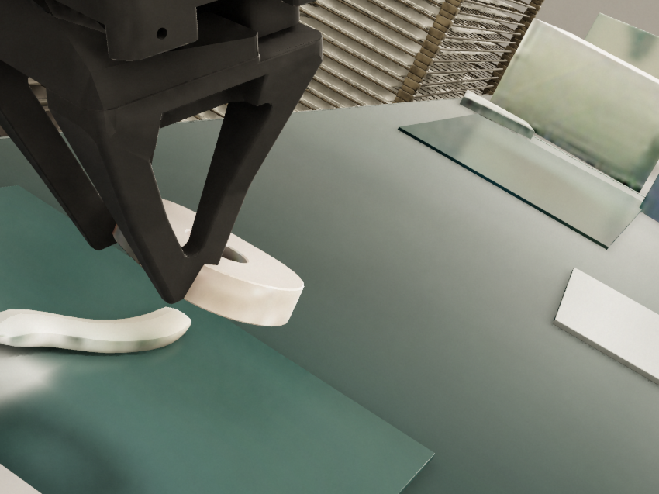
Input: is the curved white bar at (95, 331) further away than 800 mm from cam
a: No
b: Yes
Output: a
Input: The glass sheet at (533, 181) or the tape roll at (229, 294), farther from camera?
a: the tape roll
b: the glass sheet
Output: b
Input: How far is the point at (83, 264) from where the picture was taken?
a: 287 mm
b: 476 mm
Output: b
